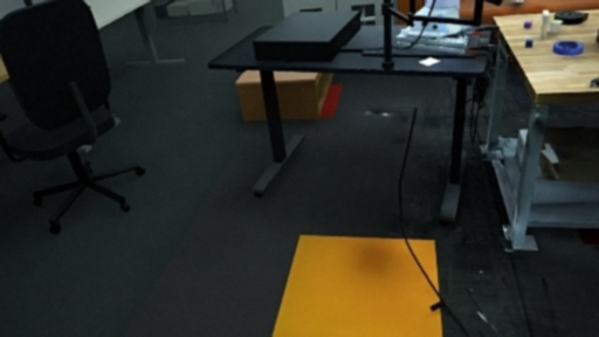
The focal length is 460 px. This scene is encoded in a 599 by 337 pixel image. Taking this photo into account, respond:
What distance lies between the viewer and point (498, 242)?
197.3cm

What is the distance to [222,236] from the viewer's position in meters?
2.234

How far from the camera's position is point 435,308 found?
5.557 feet

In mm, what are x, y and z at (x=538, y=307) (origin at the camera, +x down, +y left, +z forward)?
(509, -879, 1675)

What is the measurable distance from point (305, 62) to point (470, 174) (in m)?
1.099

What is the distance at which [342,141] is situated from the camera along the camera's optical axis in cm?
288.3

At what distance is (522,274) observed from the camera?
181.2 centimetres

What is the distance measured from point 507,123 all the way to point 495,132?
46.6cm

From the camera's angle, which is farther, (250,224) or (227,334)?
(250,224)

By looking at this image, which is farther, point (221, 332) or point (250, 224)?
point (250, 224)

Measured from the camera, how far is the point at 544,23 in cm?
187.0

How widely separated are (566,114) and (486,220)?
1.216 meters

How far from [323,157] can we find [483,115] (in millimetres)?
1095

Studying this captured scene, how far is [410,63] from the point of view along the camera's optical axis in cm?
181.8

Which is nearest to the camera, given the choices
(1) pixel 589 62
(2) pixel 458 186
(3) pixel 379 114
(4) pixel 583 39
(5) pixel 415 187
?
(1) pixel 589 62

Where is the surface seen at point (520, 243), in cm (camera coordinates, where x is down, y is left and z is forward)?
(31.7, -92.5, 191.3)

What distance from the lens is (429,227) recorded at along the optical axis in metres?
2.108
